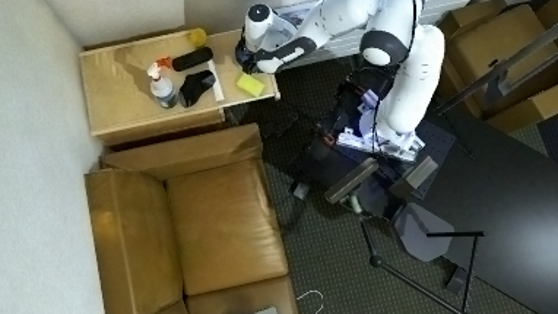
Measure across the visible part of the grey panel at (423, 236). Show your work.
Physical size ≈ 22.1 cm
Edge pixels: (393, 218), (446, 250)
Size in pixels = √((446 - 393)² + (250 - 218)²) = 62 px
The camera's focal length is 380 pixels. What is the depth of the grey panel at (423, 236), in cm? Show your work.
Depth = focal length × physical size / size in pixels = 380 × 22.1 / 62 = 135.5 cm
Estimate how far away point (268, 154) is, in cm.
233.4
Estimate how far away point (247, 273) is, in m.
1.766
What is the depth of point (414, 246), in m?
1.413
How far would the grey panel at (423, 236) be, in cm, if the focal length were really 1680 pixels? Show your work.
Depth = focal length × physical size / size in pixels = 1680 × 22.1 / 62 = 598.8 cm
